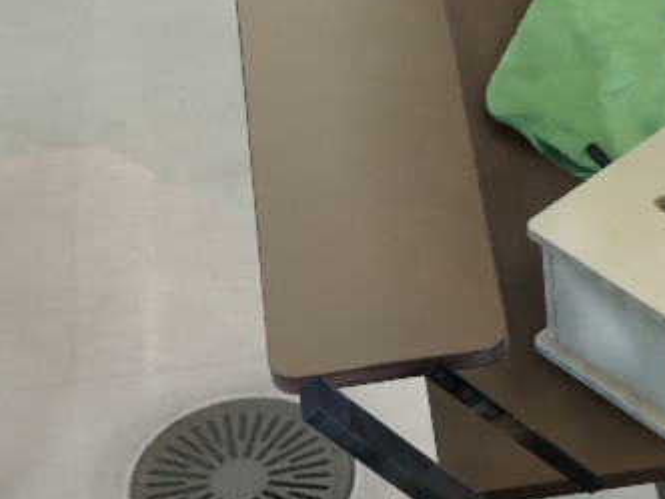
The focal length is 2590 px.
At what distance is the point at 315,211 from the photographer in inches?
66.20

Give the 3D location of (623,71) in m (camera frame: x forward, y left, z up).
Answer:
(1.936, -0.218, 0.134)

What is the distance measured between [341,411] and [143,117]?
157.3 centimetres

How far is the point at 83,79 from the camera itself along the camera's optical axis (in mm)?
3167

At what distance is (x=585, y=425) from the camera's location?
169.0 cm

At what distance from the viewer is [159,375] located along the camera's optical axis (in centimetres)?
277.2

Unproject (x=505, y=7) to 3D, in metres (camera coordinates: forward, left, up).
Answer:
(2.025, -0.135, 0.190)

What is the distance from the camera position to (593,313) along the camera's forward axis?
1679 millimetres

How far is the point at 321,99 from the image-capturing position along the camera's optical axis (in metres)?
1.764

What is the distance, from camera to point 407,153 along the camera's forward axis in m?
1.712

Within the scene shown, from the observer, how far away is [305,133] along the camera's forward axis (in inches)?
68.51

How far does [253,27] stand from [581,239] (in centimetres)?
31.7

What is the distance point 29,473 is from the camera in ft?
8.817

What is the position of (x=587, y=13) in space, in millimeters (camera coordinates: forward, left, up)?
(2000, -198, 183)
